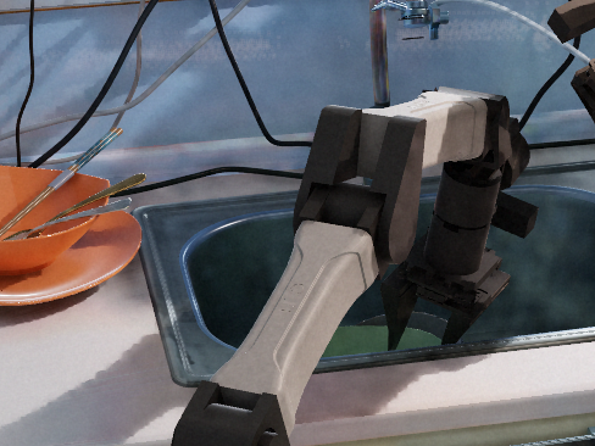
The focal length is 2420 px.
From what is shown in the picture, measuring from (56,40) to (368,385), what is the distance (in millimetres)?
612

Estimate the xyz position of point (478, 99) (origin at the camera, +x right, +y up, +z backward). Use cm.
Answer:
(16.7, 11.4, -222.4)

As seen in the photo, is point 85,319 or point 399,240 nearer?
point 399,240

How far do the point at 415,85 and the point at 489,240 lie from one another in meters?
0.198

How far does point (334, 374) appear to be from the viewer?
2.241 meters

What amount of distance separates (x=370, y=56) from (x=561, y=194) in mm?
262

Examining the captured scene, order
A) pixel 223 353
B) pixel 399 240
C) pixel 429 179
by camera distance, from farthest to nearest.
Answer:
1. pixel 429 179
2. pixel 223 353
3. pixel 399 240

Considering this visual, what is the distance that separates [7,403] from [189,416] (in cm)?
36.5

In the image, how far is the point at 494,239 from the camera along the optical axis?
262.9 centimetres

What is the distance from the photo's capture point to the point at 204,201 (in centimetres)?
260.1

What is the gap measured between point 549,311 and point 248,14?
0.464 meters

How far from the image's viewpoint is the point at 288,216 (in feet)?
8.464

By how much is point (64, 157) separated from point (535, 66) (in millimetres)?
534

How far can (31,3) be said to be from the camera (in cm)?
253.4

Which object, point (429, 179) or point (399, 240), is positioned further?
point (429, 179)

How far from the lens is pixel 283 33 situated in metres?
2.641

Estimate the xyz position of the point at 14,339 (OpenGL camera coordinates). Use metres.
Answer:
(-0.272, -0.112, -2.329)

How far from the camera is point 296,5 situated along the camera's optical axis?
2630 millimetres

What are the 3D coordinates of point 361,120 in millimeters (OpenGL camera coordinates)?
(55, 89, -2088)

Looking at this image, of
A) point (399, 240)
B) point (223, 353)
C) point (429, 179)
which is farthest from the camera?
point (429, 179)

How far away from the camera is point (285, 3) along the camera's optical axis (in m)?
2.627

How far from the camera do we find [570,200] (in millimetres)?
2606

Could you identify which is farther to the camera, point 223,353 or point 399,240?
point 223,353
